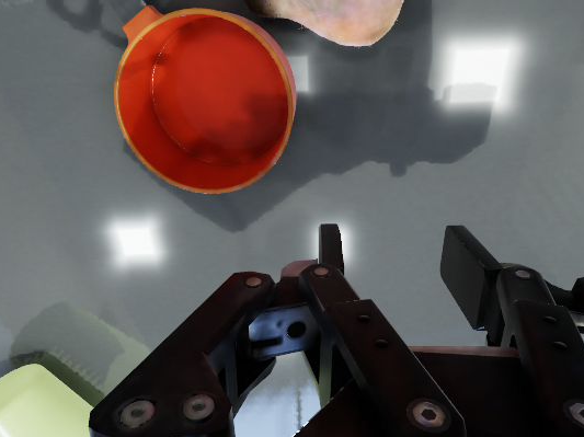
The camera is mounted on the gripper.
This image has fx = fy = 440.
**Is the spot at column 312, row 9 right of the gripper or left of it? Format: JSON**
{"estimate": "left"}

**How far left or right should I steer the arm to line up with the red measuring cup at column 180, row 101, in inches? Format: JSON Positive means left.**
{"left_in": 3.6}

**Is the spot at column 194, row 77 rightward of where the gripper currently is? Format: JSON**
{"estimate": false}

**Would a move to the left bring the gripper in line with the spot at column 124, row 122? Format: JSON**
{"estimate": true}

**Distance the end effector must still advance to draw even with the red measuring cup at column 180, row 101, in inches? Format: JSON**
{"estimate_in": 2.4}

